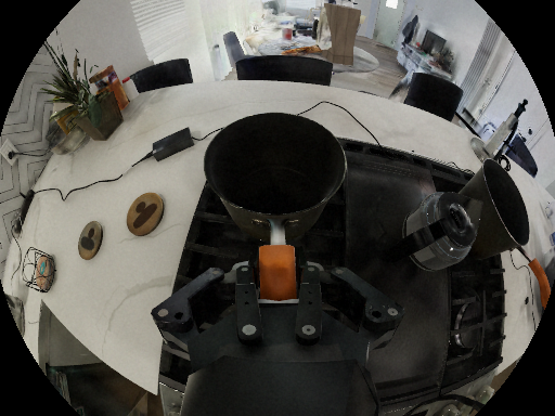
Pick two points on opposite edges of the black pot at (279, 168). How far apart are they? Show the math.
Actual size ≈ 14.0 cm
Edges: (206, 177), (316, 221)
Size in the image = √((316 - 206)² + (221 - 177)²) = 118 px
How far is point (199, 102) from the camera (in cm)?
55.3
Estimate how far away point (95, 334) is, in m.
0.23
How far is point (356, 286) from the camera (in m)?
0.11
